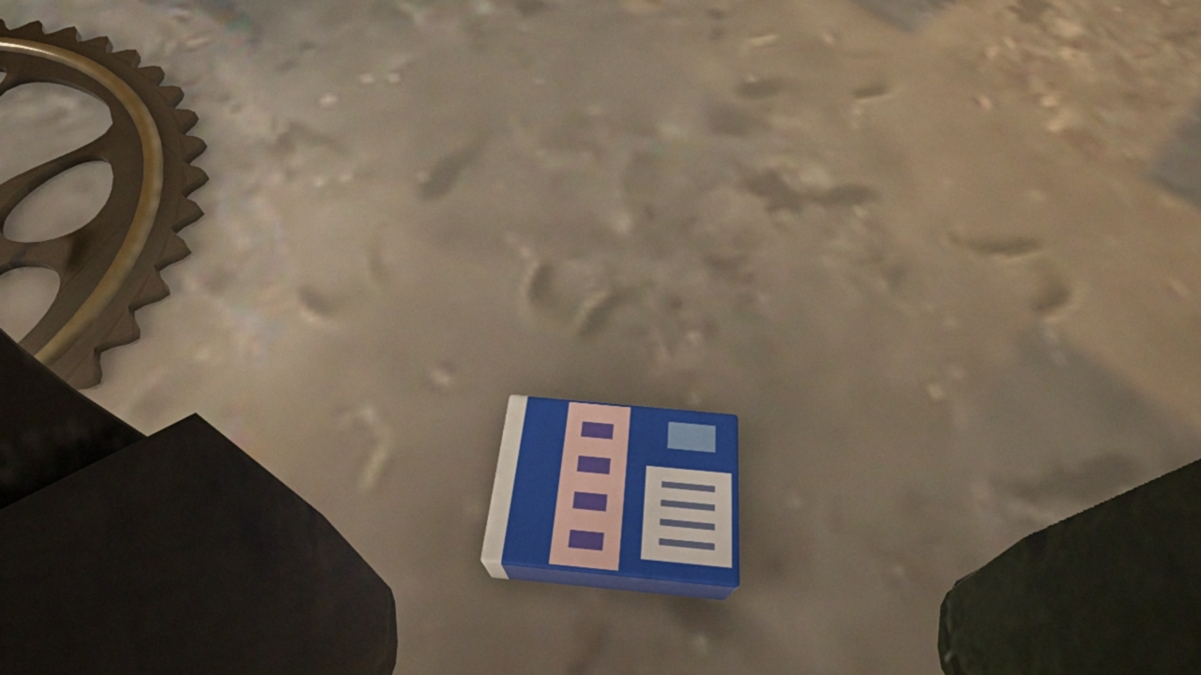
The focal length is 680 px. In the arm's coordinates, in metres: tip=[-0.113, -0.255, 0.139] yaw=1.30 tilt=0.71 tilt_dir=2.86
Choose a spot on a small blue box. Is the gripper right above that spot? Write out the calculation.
Small blue box: pixel (628, 501)
Going straight down, the gripper lands at: (632, 638)
Offset right in the picture ≈ -0.002 m
Offset up in the picture ≈ 0.026 m
Picture right, in the arm's axes = (cos(yaw), sin(yaw)) = (cos(1.30), sin(1.30)) = (0.267, 0.964)
Picture up, in the arm's axes = (-sin(yaw), cos(yaw)) = (-0.964, 0.267)
Move = offset right × picture right + offset up × picture up = -0.002 × (0.267, 0.964) + 0.026 × (-0.964, 0.267) = (-0.026, 0.005) m
Goal = tip + move = (-0.113, -0.255) + (-0.026, 0.005) = (-0.139, -0.250) m
Length of the move = √((-0.026)² + 0.005²) = 0.026 m
Lined up (within 0.02 m)? 0.026 ≥ 0.02, so no
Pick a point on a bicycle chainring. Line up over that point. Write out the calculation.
Bicycle chainring: pixel (155, 137)
Going straight down, the gripper lands at: (632, 638)
Offset right in the picture ≈ -0.155 m
Offset up in the picture ≈ 0.152 m
Picture right, in the arm's axes = (cos(yaw), sin(yaw)) = (cos(1.30), sin(1.30)) = (0.267, 0.964)
Picture up, in the arm's axes = (-sin(yaw), cos(yaw)) = (-0.964, 0.267)
Move = offset right × picture right + offset up × picture up = -0.155 × (0.267, 0.964) + 0.152 × (-0.964, 0.267) = (-0.188, -0.109) m
Goal = tip + move = (-0.113, -0.255) + (-0.188, -0.109) = (-0.301, -0.364) m
Length of the move = √((-0.188)² + (-0.109)²) = 0.217 m
Lined up before the move (within 0.02 m)? 0.217 ≥ 0.02, so no
